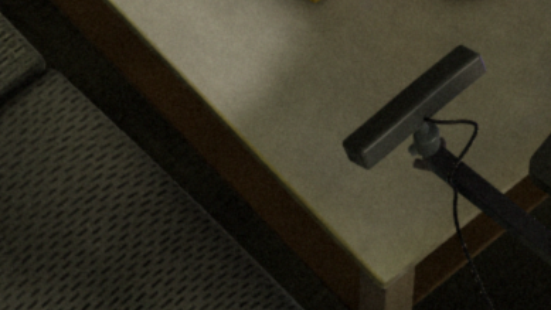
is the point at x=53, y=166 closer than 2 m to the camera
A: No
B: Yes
A: No
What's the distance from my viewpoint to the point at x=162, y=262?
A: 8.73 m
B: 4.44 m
B: 4.44 m
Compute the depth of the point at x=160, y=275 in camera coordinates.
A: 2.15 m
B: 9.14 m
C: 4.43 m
C: 4.43 m
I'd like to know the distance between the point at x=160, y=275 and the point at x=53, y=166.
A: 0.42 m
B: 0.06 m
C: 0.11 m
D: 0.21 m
D: 0.21 m
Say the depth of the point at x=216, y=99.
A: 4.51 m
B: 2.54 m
A: 4.51 m
